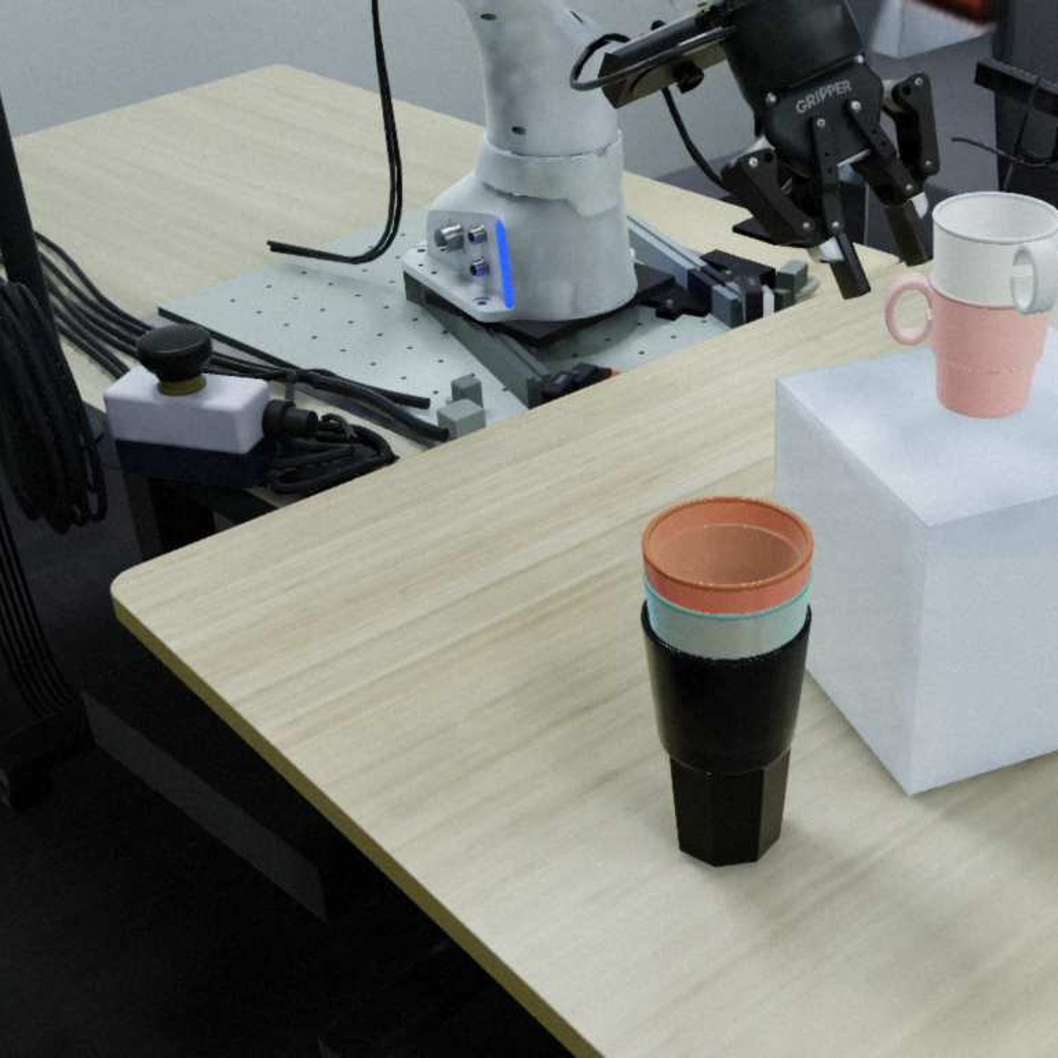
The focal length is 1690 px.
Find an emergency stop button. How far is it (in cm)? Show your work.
Location: (152, 411)
Endpoints: (127, 373), (264, 476)
Apparent span = √((264 − 127)² + (476 − 373)²) = 171 px
Real span ≈ 13.0 cm
Depth = focal length × real span / apparent span = 1690 × 13.0 / 171 = 128.5 cm
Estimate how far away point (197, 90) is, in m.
2.158
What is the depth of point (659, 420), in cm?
119.0
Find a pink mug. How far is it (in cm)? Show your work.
Location: (982, 349)
Endpoints: (885, 320), (1033, 372)
Apparent span = √((1033 − 885)² + (372 − 320)²) = 157 px
Real span ≈ 7.8 cm
Depth = focal length × real span / apparent span = 1690 × 7.8 / 157 = 84.0 cm
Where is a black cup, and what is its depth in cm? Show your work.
Location: (699, 700)
Endpoints: (657, 732), (794, 736)
Apparent span = √((794 − 657)² + (736 − 732)²) = 137 px
Real span ≈ 6.3 cm
Depth = focal length × real span / apparent span = 1690 × 6.3 / 137 = 77.7 cm
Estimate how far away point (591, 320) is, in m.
1.453
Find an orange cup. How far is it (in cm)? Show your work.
Location: (704, 555)
Endpoints: (642, 555), (812, 555)
Apparent span = 812 − 642 = 170 px
Real span ≈ 7.4 cm
Depth = focal length × real span / apparent span = 1690 × 7.4 / 170 = 73.6 cm
